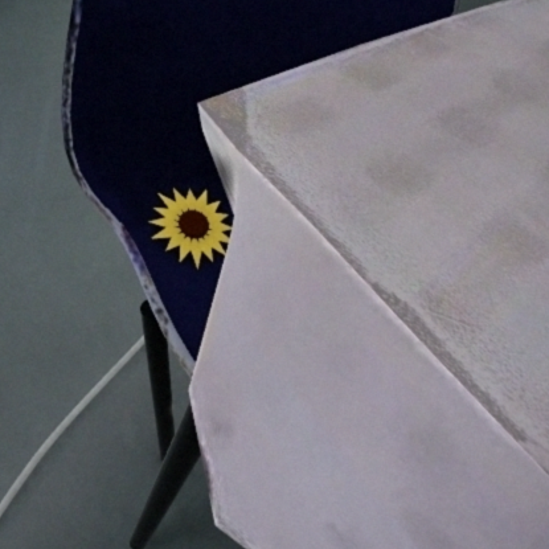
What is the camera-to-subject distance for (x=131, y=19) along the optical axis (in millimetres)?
640

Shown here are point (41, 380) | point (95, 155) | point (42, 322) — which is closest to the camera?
point (95, 155)

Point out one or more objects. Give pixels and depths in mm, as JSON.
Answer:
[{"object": "yellow sunflower", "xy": [199, 224], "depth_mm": 708}]

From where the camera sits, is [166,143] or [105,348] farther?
[105,348]

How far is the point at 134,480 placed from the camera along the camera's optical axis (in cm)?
101.2

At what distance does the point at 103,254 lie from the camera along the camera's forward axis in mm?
1324

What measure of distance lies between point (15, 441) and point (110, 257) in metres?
0.425

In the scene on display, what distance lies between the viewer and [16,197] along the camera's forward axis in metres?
1.405

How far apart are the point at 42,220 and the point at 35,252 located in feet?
0.312

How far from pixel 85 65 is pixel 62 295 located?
0.685m

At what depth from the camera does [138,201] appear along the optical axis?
27.89 inches

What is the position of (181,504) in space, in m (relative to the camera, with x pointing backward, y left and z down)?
(-0.996, 0.141, 0.350)

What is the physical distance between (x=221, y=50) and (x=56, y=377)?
679 millimetres

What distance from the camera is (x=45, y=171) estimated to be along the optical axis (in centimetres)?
147.6

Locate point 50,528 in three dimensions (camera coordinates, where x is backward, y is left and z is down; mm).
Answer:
(-947, 325, 368)

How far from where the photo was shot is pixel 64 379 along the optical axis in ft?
3.662

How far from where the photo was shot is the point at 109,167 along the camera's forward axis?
0.688m

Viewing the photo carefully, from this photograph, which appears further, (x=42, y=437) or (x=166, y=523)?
(x=42, y=437)
